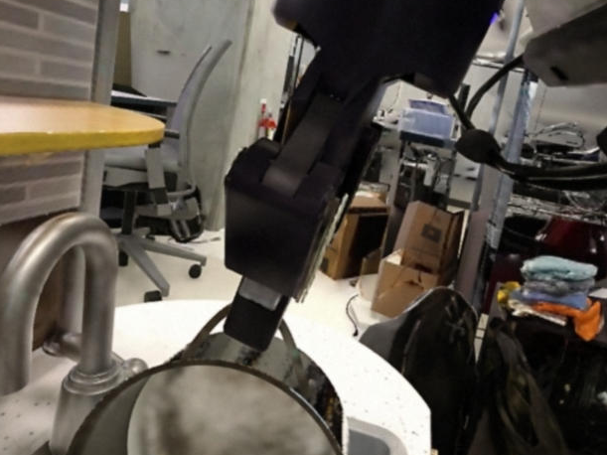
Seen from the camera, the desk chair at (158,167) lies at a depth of 1612 mm.
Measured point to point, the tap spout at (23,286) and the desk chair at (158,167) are 1463 mm apart.
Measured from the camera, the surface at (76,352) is 377 mm away.
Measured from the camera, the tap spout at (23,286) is 224 mm away.
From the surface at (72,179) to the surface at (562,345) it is 1118 mm.
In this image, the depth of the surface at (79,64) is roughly 373 mm.
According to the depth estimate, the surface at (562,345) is 1051 mm from the camera.
